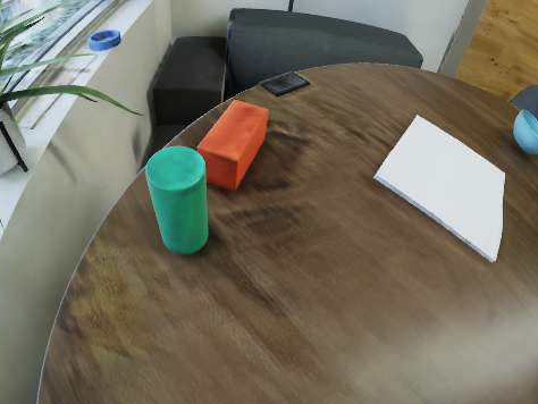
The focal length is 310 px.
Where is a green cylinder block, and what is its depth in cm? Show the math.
Location: (165, 170)
Edges: (153, 202), (206, 198)
Size in pixels = sqrt((206 - 153)**2 + (202 - 198)**2) = 53 px
Real size ~ 2.6 cm
Distance = focal length * real size / size in pixels = 310 * 2.6 / 53 = 15.2 cm
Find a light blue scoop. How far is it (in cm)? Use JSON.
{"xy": [524, 123], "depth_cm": 26.5}
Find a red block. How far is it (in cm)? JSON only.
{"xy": [243, 140], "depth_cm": 20.2}
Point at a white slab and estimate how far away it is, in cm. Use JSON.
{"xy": [453, 181], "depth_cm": 23.2}
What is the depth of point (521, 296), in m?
0.16
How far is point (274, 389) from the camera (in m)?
0.13
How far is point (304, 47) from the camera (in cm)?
120.5
